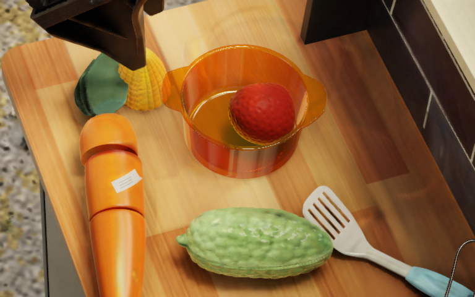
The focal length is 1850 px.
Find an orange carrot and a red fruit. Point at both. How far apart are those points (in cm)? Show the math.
Orange carrot: at (116, 167), depth ≈ 112.6 cm
Red fruit: at (258, 103), depth ≈ 115.5 cm
Gap across the image ≈ 9.6 cm
Depth gap = 115.5 − 112.6 = 2.9 cm
Total distance = √(gap across the image² + depth gap²) = √(9.6² + 2.9²) = 10.0 cm
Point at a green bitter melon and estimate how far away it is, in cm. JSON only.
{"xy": [293, 271], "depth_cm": 110.9}
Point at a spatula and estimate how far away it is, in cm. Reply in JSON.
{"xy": [423, 281], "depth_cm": 112.0}
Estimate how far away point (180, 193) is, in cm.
116.2
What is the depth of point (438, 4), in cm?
111.9
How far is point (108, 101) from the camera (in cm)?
117.6
